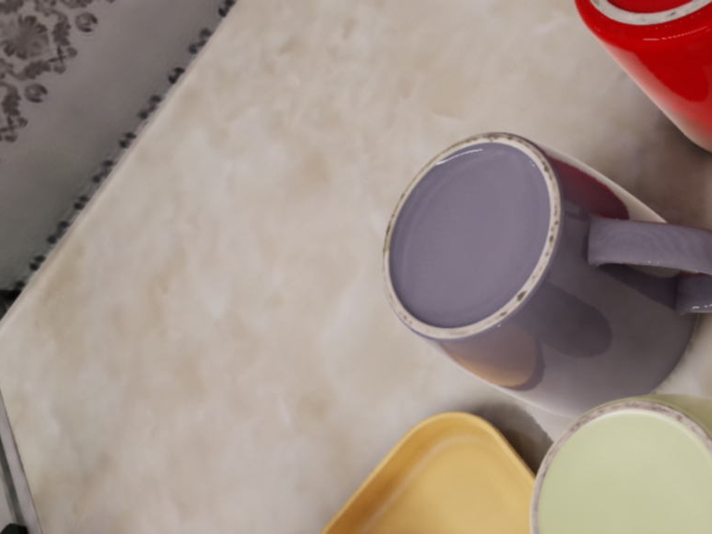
Need to know the nearer one: point (x=263, y=25) or the purple gray mug at (x=560, y=311).
A) the purple gray mug at (x=560, y=311) B) point (x=263, y=25)
A) the purple gray mug at (x=560, y=311)
So how far away from us is point (x=239, y=134) in this picture?
A) 1.06 meters B) 0.61 meters
B) 0.61 meters
What depth would a depth sensor at the camera report for point (x=310, y=208)?
A) 2.54 meters B) 0.54 meters C) 1.17 meters D) 0.25 meters
B) 0.54 meters
Looking at this photo, what's the depth of point (x=463, y=225)?
A) 0.23 meters B) 0.35 meters C) 0.55 meters D) 0.85 meters
B) 0.35 meters
From this vantage point, how far off is point (x=171, y=280)?
A) 0.60 meters B) 1.14 meters
A) 0.60 meters
Hey, which is nearer the camera, point (x=166, y=371) or point (x=75, y=228)?
A) point (x=75, y=228) B) point (x=166, y=371)
B) point (x=166, y=371)
what is distance between the purple gray mug at (x=560, y=311) and point (x=463, y=225)
A) 0.05 meters B) 0.03 meters
A) 0.05 meters
How far does point (x=239, y=134) sit from point (x=171, y=280)?
A) 0.09 meters B) 0.14 meters
A) 0.09 meters
